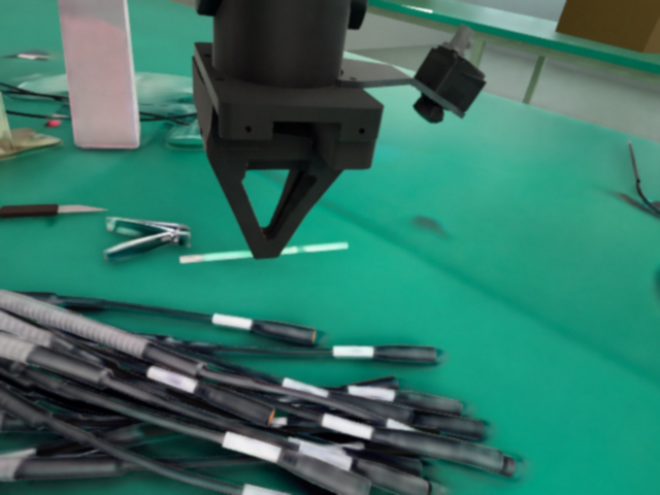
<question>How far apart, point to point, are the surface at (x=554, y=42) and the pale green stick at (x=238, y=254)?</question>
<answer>193.8 cm</answer>
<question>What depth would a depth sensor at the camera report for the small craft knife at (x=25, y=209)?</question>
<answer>30.3 cm</answer>
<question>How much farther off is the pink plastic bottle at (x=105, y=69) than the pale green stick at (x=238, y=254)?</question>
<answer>12.1 cm</answer>
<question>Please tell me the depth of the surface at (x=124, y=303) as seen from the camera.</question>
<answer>24.1 cm</answer>
